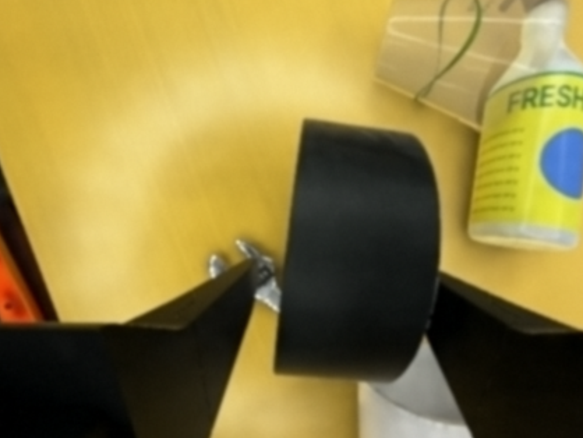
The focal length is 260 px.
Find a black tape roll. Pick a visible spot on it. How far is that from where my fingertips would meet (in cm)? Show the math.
Where the fingertips would meet: at (331, 270), depth ≈ 11.2 cm
Black tape roll: at (361, 180), depth ≈ 8.7 cm
Forward = object depth − fingertip depth = 8.7 − 11.2 = -2.5 cm
Right of the fingertips ≈ 0.8 cm
Down from the fingertips ≈ -3.4 cm
Distance = √(forward² + right² + down²) = √((-2.5)² + 0.8² + (-3.4)²) = 4.3 cm
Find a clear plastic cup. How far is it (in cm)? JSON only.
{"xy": [488, 45], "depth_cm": 16.0}
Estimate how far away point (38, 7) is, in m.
0.19
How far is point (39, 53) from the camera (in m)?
0.18
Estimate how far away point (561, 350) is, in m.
0.05
